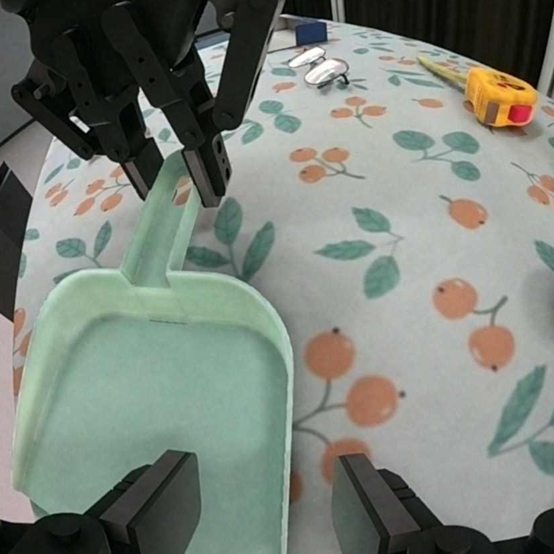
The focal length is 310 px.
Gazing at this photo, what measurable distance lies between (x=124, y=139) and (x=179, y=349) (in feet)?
0.328

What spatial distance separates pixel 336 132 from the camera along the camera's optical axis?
0.220 meters

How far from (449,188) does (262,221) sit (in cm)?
11.7

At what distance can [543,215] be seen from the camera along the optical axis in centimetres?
14.4

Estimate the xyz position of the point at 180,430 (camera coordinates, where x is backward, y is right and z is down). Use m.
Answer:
(-0.112, -0.039, 0.062)

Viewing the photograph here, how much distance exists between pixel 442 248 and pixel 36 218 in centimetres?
33.5

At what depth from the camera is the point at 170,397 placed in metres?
0.121

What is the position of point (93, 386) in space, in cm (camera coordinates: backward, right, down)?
(-12.8, -9.0, 5.3)

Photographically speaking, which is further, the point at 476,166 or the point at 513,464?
the point at 476,166

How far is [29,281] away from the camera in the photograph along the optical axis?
0.187 metres

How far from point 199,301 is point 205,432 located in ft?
0.178

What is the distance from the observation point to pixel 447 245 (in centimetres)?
14.5

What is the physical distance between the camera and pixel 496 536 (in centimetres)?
6.7

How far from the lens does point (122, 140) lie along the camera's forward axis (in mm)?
121

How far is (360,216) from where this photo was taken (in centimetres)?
16.5

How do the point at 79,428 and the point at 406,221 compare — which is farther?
the point at 406,221

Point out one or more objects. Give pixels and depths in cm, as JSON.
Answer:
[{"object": "yellow tape measure", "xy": [508, 98], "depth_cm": 17.5}, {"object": "glasses", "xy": [324, 69], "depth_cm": 27.5}]

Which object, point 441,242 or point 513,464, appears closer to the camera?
point 513,464
